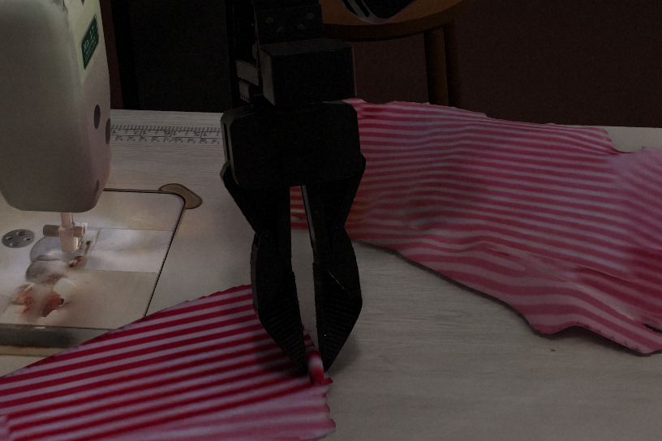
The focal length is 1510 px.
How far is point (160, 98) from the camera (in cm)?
165.3
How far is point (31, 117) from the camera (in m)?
0.986
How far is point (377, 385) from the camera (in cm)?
97.6
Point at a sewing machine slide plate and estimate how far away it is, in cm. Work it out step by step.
Location: (115, 248)
Opposite edges: (93, 248), (166, 252)
Size in the image = sqrt((166 - 93)^2 + (252 - 248)^2) = 73 px
Actual size ≈ 5.5 cm
Distance from the camera = focal length * actual size / size in the image = 1510 * 5.5 / 73 = 113.8 cm
